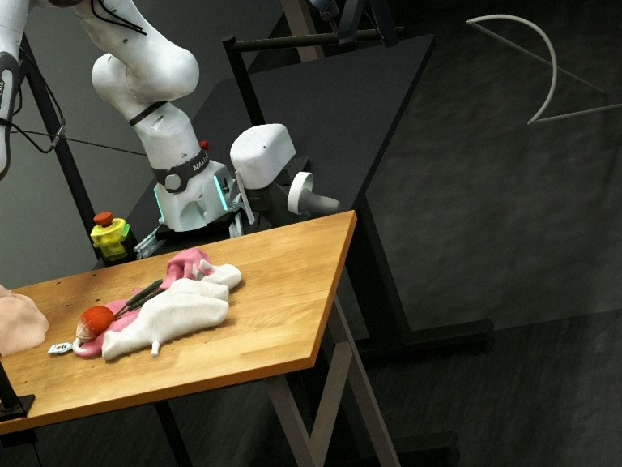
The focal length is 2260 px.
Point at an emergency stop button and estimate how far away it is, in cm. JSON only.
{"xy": [111, 245], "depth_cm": 482.8}
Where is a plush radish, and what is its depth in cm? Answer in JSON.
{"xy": [87, 333], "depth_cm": 422.7}
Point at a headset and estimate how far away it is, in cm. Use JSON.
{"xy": [259, 166], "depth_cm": 457.6}
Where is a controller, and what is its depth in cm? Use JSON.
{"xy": [306, 199], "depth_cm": 458.2}
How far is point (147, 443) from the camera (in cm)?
583.9
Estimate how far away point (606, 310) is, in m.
5.70
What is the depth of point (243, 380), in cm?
398.4
